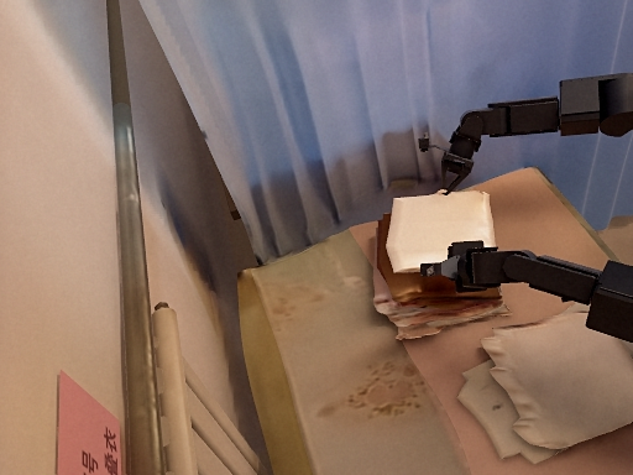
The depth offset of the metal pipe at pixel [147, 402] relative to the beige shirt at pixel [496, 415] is -0.45 metres.
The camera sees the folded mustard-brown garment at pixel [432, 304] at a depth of 1.33 metres.
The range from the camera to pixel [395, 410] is 1.26 metres.
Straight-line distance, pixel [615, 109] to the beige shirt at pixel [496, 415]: 0.68 metres.
